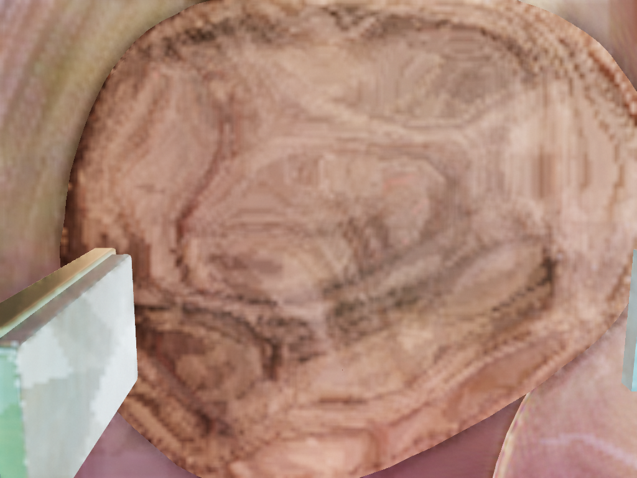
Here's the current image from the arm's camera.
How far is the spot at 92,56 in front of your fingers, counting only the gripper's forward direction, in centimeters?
Estimated 6.3 cm.
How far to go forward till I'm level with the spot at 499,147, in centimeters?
The spot at 499,147 is 2.9 cm ahead.
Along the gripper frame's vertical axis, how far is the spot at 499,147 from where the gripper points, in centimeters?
The up/down move of the end effector in its own frame that lines it up with the spot at 499,147 is 2.7 cm up.
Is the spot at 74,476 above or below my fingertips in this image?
The spot at 74,476 appears below the fingertips in the image.
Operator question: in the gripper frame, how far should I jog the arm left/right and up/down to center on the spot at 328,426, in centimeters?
The gripper should go 0.9 cm left and 3.6 cm down.
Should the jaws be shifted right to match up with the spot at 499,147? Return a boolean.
true
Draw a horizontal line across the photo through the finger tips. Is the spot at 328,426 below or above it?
The spot at 328,426 appears below the finger tips in the photo.
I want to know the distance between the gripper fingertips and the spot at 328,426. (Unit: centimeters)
Around 4.8 cm, I'd say.
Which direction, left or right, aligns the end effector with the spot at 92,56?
The spot at 92,56? left.
